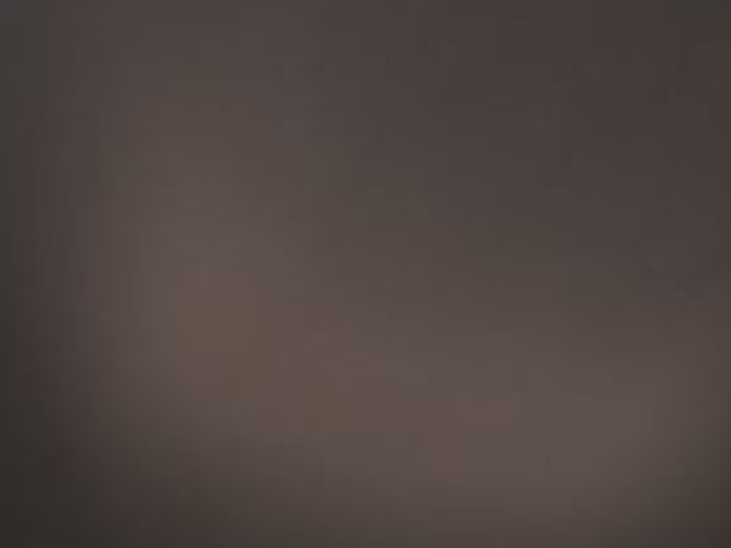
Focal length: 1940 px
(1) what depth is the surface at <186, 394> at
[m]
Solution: About 0.077 m
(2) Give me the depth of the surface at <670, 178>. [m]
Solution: About 0.076 m
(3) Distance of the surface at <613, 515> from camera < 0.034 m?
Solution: No
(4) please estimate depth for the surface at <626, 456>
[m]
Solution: About 0.078 m
